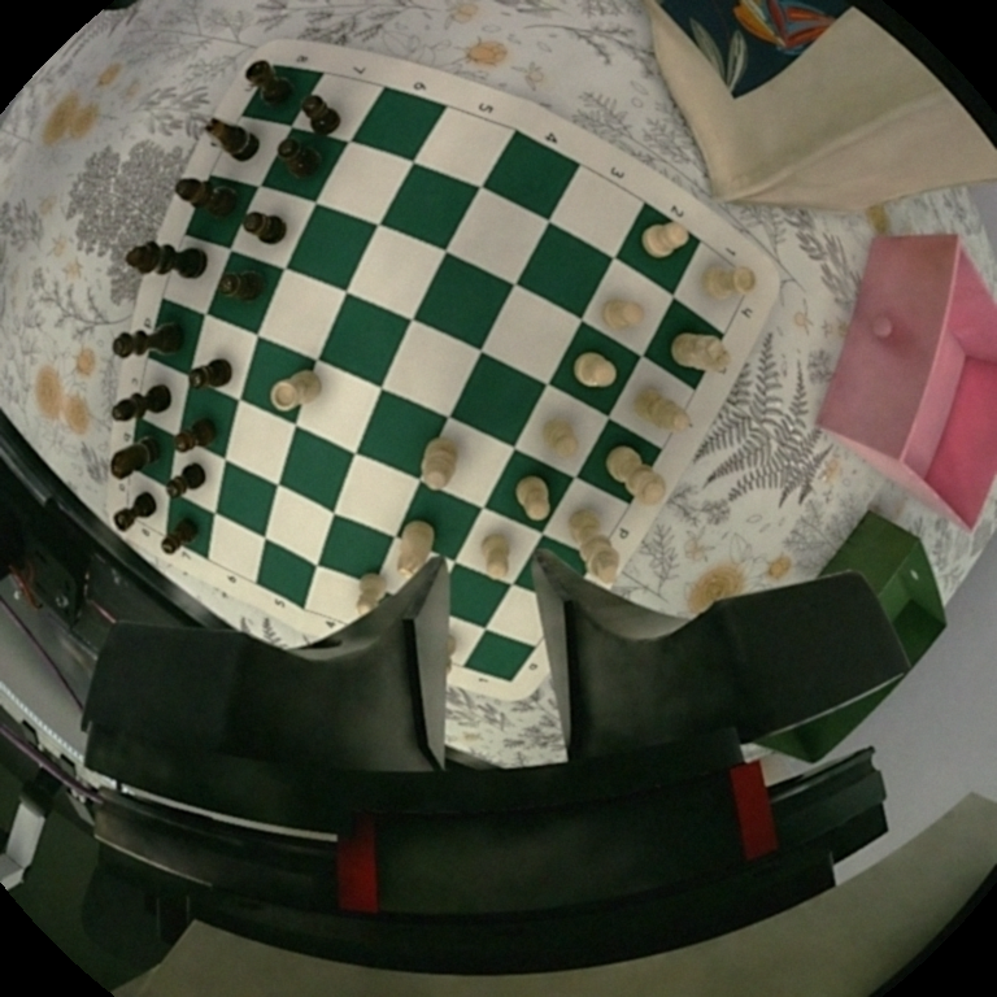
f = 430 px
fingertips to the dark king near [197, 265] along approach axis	0.128 m
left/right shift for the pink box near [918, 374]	right by 0.234 m
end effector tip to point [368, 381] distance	0.114 m
